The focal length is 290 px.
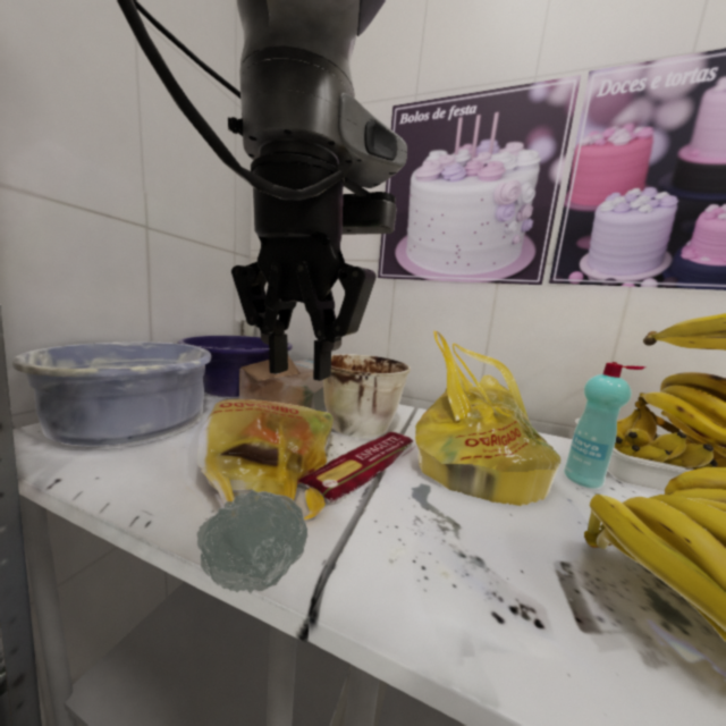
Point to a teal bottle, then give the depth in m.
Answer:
(587, 465), 0.522 m

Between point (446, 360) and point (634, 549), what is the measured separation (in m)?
0.329

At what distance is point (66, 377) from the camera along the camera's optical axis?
458 millimetres

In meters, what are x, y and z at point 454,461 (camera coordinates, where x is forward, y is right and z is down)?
(0.469, 0.149, 0.161)

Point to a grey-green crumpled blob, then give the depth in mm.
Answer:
(233, 558), 281 mm

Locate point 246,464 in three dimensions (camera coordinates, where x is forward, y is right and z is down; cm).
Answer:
(44.3, -18.0, 15.7)

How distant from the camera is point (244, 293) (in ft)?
0.896

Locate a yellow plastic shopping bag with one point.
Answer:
(517, 467)

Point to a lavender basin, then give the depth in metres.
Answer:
(155, 399), 0.532 metres

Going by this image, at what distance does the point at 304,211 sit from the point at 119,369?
0.457 metres

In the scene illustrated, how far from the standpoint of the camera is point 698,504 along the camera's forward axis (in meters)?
0.275

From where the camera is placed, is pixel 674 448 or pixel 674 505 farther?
pixel 674 448

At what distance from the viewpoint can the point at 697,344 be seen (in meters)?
0.493

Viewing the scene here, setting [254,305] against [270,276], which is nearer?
[270,276]

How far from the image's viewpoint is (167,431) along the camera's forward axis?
1.846ft

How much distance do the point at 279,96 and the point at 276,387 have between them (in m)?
0.612

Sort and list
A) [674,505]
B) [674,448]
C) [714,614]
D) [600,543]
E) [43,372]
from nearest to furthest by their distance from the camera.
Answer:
1. [714,614]
2. [674,505]
3. [600,543]
4. [43,372]
5. [674,448]

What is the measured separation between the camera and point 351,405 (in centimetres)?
60.1

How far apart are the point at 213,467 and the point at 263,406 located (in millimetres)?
127

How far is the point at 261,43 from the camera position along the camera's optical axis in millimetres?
188

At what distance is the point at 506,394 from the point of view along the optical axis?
1.889ft
